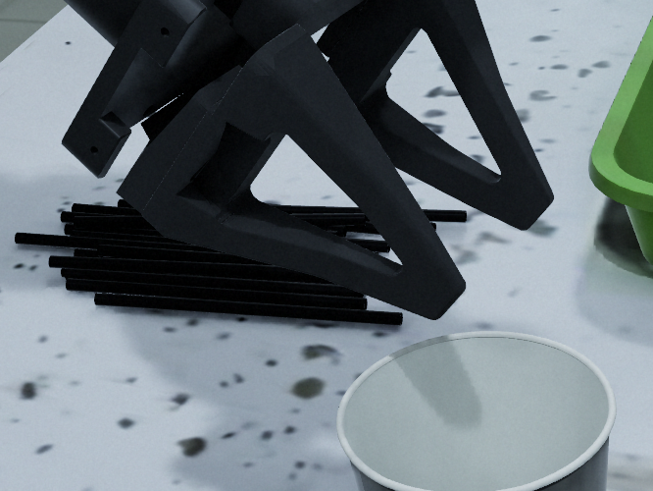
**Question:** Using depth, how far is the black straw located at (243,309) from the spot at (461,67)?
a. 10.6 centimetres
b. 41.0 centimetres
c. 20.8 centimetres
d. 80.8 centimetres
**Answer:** c

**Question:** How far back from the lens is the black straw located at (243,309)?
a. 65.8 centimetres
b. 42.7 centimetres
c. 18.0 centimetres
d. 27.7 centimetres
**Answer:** a

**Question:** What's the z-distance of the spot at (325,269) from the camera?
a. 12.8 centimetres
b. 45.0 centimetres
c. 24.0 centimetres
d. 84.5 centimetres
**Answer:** b

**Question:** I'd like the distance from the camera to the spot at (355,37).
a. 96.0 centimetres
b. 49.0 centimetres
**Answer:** b

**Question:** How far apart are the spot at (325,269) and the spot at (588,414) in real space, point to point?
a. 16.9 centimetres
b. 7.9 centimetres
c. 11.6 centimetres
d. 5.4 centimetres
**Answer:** b

